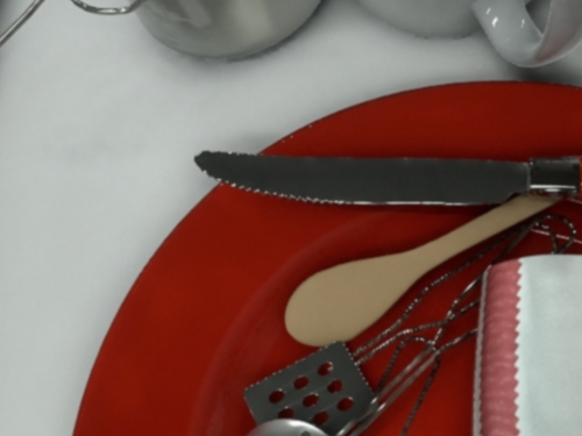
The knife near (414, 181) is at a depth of eight inches.
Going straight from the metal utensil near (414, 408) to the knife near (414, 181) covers three inches.
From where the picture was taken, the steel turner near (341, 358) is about eight inches away.
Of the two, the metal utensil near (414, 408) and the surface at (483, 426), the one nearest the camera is the surface at (483, 426).
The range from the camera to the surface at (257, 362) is eight inches.
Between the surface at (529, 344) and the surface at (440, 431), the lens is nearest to the surface at (529, 344).
